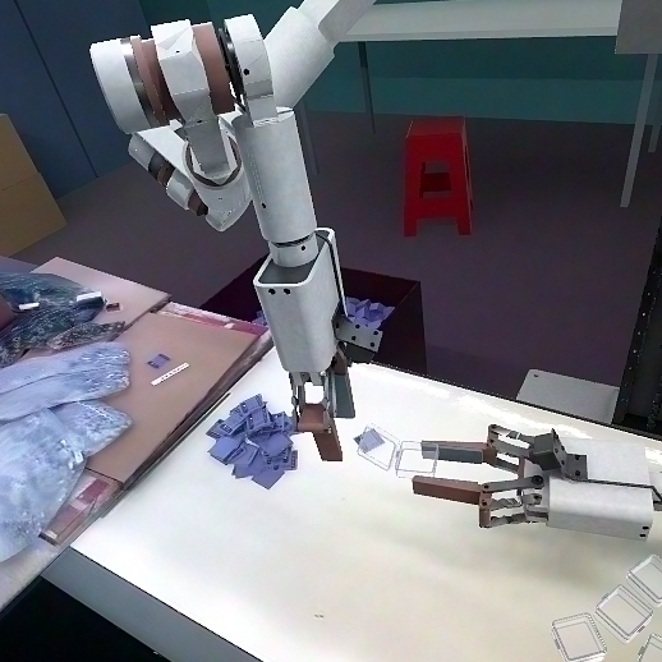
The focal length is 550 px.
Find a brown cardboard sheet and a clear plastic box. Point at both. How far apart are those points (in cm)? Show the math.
Brown cardboard sheet: pixel (189, 343), depth ≈ 90.6 cm
Clear plastic box: pixel (573, 647), depth ≈ 48.8 cm
Gap in the image plane ≈ 57.1 cm
Depth gap = 90.6 - 48.8 = 41.8 cm
Straight-line distance = sqrt(gap in the image plane^2 + depth gap^2) = sqrt(57.1^2 + 41.8^2) = 70.8 cm
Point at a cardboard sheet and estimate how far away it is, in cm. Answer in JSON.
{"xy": [137, 303], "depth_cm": 102.4}
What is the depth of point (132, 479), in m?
0.72
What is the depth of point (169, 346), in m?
0.91
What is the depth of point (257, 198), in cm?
36.8
